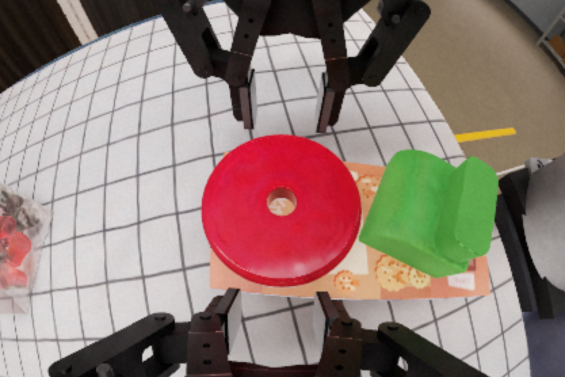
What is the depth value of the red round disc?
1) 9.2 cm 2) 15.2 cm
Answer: 2
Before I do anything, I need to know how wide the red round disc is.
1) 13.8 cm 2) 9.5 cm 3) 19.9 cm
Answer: 2
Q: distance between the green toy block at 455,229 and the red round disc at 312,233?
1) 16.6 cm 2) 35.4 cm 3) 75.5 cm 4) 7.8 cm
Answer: 4
